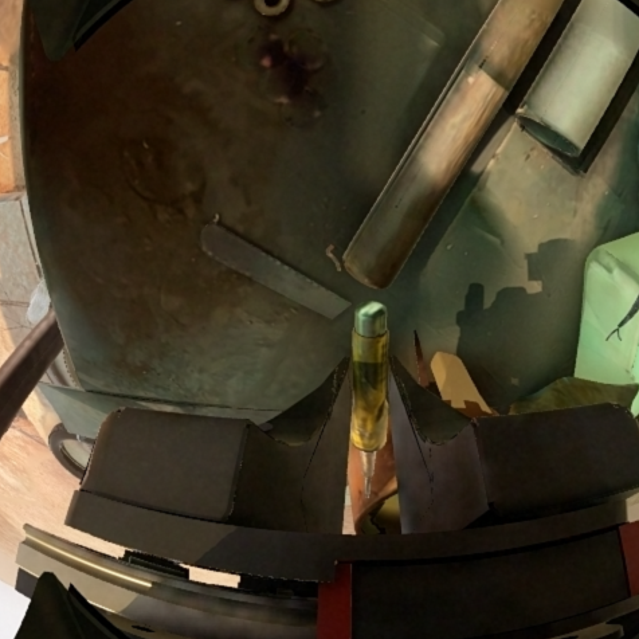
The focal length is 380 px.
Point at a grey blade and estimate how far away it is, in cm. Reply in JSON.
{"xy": [273, 275], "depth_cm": 25.8}
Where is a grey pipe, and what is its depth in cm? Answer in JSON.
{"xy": [603, 62], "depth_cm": 16.4}
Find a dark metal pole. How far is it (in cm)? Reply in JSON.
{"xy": [19, 383], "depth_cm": 23.7}
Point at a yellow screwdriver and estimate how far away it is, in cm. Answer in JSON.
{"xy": [373, 322], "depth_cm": 12.9}
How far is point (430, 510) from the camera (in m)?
0.06
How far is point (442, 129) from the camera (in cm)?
19.3
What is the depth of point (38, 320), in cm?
107.2
